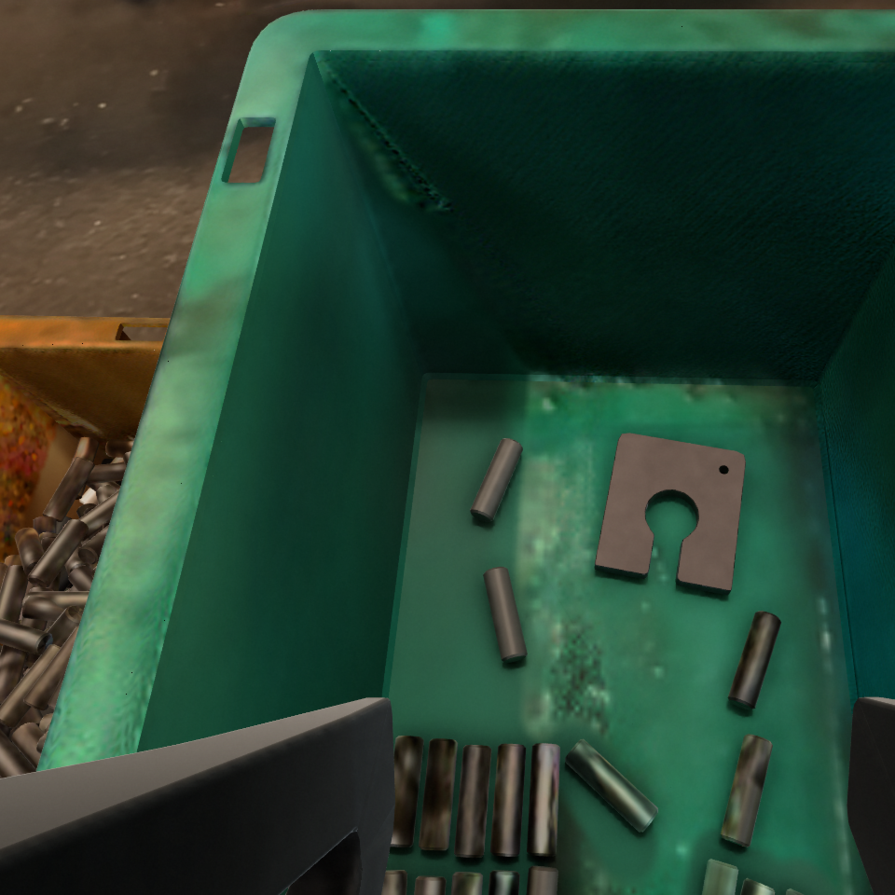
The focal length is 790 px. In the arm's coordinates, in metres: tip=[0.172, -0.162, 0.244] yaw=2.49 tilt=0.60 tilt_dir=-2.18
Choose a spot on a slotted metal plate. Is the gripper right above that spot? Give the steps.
Slotted metal plate: pixel (705, 571)
Going straight down, the gripper lands at: (589, 800)
Gap right in the picture ≈ 0.044 m
Gap up in the picture ≈ 0.076 m
Picture right, in the arm's axes = (cos(yaw), sin(yaw)) = (cos(2.49), sin(2.49)) = (-0.795, 0.606)
Picture up, in the arm's axes = (-sin(yaw), cos(yaw)) = (-0.606, -0.795)
Move = gap right · picture right + gap up · picture up = 0.044 · (-0.795, 0.606) + 0.076 · (-0.606, -0.795) = (-0.081, -0.034) m
New position = tip + move = (0.172, -0.162) + (-0.081, -0.034) = (0.091, -0.196) m
Length of the move = √((-0.081)² + (-0.034)²) = 0.088 m
Lined up (within 0.02 m)? 0.088 ≥ 0.02, so no
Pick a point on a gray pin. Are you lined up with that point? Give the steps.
Gray pin: pixel (507, 643)
Going straight down, the gripper lands at: (589, 800)
Gap right in the picture ≈ -0.028 m
Gap up in the picture ≈ 0.049 m
Picture right, in the arm's axes = (cos(yaw), sin(yaw)) = (cos(2.49), sin(2.49)) = (-0.795, 0.606)
Picture up, in the arm's axes = (-sin(yaw), cos(yaw)) = (-0.606, -0.795)
Move = gap right · picture right + gap up · picture up = -0.028 · (-0.795, 0.606) + 0.049 · (-0.606, -0.795) = (-0.007, -0.056) m
New position = tip + move = (0.172, -0.162) + (-0.007, -0.056) = (0.165, -0.218) m
Length of the move = √((-0.007)² + (-0.056)²) = 0.056 m
Lined up (within 0.02 m)? 0.056 ≥ 0.02, so no
